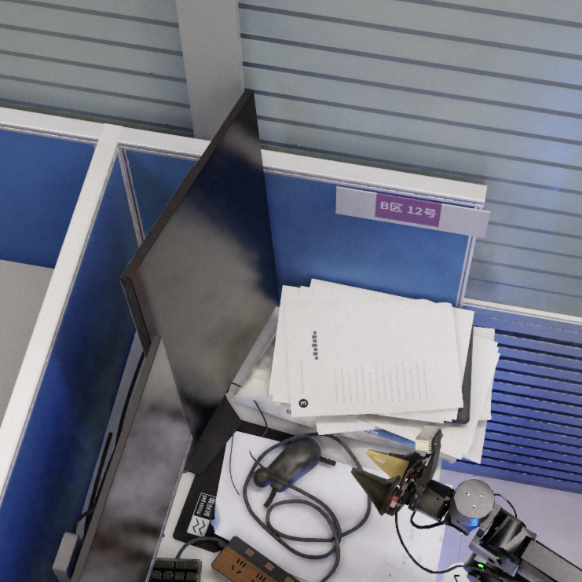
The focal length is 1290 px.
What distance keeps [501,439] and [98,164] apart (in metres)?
1.218

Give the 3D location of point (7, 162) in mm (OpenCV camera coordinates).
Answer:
(-480, -216, 2202)

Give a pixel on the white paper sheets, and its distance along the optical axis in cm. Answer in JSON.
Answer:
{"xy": [325, 296], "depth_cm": 230.0}

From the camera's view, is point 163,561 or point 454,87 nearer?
point 454,87

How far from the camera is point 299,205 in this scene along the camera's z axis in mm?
2129

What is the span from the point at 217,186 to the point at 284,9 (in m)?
0.274

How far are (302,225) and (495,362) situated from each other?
43.8 centimetres

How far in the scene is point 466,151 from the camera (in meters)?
1.995

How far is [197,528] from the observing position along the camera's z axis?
2219 mm

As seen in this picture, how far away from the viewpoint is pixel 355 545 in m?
2.197

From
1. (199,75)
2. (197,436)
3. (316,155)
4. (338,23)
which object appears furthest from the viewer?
(197,436)

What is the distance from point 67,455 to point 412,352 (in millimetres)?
618

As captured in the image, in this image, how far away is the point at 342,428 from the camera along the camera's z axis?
2227 mm

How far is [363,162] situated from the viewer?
207.8 cm

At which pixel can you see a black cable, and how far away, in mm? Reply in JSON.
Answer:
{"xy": [335, 567], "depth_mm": 2162}

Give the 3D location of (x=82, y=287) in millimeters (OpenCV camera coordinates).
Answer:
(-325, -5, 2016)

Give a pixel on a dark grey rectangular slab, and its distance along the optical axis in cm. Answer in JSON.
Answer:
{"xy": [460, 414], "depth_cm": 221.6}

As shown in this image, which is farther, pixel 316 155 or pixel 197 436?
pixel 197 436

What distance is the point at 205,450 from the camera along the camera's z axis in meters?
2.288

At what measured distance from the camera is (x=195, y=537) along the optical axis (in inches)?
87.04

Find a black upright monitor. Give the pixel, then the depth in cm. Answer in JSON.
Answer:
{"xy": [176, 269], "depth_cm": 187.4}
